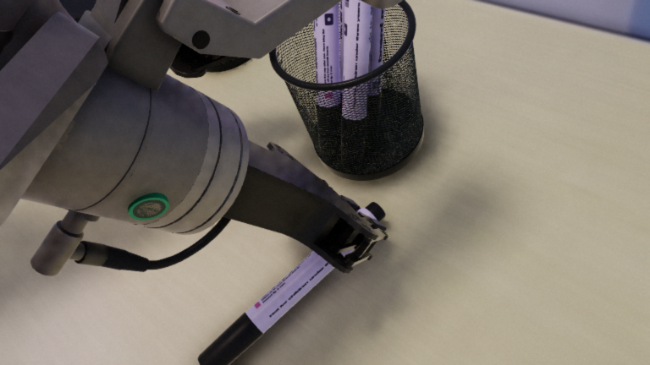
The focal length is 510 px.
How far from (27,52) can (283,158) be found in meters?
0.17

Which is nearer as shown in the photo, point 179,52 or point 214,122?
point 214,122

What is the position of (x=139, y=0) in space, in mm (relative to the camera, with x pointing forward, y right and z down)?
(145, -53, -52)

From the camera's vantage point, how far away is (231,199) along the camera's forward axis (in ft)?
0.64

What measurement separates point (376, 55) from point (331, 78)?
3.5 centimetres

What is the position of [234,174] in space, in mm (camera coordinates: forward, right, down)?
(192, -34, -3)

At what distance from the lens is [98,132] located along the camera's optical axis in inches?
5.70

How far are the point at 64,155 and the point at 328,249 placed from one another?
0.15 meters

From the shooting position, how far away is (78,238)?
0.619 ft

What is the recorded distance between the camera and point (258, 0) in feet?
0.57

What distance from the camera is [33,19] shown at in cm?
13.0

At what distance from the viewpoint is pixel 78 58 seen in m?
0.12

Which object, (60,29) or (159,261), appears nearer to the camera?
(60,29)

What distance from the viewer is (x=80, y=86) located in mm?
115

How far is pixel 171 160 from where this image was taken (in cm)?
16.7

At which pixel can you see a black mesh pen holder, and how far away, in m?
(393, 162), 0.369 m

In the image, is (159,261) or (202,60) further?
(202,60)

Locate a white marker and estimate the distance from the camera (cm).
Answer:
(272, 305), 30.7 cm

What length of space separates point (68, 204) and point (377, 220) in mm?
206
